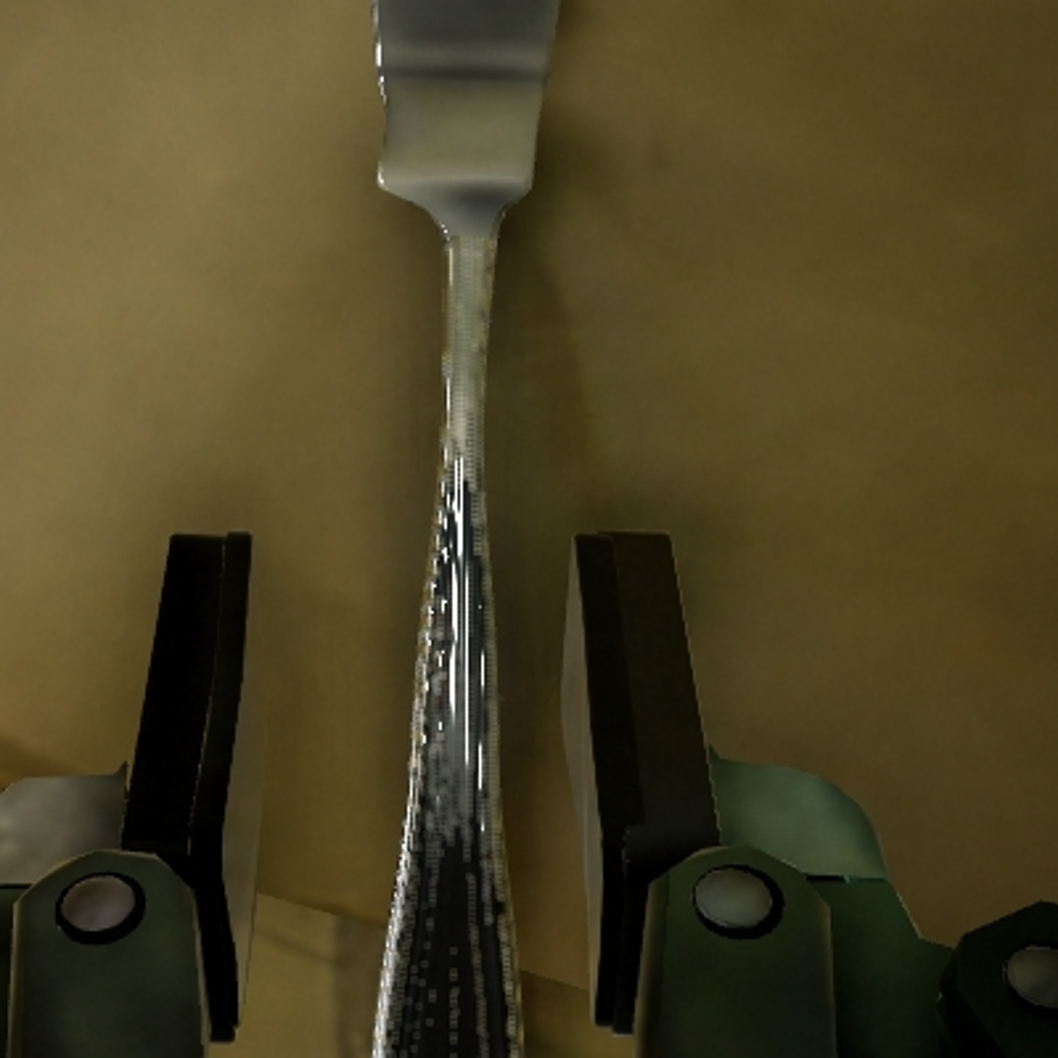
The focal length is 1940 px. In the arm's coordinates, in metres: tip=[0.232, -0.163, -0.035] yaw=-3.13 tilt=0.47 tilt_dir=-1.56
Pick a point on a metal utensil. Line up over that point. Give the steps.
Metal utensil: at (435, 56)
Going straight down, the gripper lands at: (424, 547)
Gap right in the image ≈ 0.002 m
Gap up in the image ≈ 0.048 m
Image right, in the arm's axes = (cos(yaw), sin(yaw)) = (cos(-3.13), sin(-3.13)) = (-1.000, -0.012)
Image up, in the arm's axes = (-sin(yaw), cos(yaw)) = (0.012, -1.000)
Move = gap right × image right + gap up × image up = 0.002 × (-1.000, -0.012) + 0.048 × (0.012, -1.000) = (-0.001, -0.048) m
Target = tip + move = (0.232, -0.163) + (-0.001, -0.048) = (0.231, -0.211) m
Length of the move = √((-0.001)² + (-0.048)²) = 0.048 m
Lined up to begin with (within 0.02 m)? 0.048 ≥ 0.02, so no
